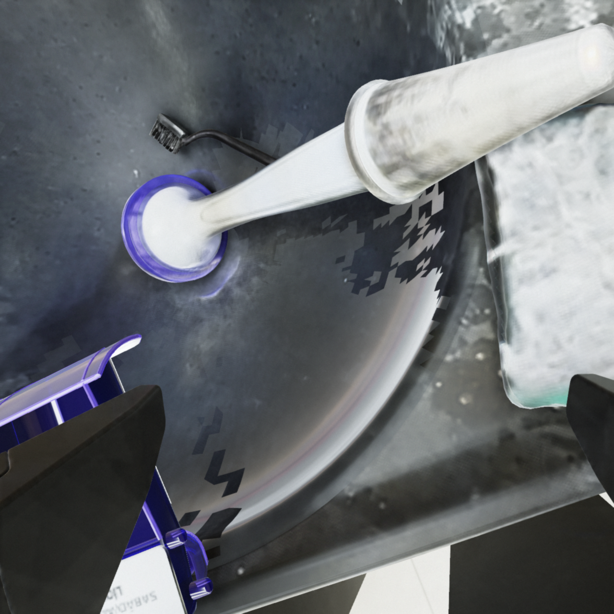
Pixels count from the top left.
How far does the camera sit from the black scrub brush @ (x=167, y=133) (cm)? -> 44.9 centimeters, roughly.
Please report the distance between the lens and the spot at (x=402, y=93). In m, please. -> Maybe 0.215 meters.
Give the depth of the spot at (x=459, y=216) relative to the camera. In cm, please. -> It's 25.9 centimeters away.
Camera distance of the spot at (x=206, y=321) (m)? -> It's roughly 0.453 meters from the lens.
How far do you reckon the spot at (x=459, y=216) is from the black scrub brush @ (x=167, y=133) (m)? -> Straight line: 0.297 meters.
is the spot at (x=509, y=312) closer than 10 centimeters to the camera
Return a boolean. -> false
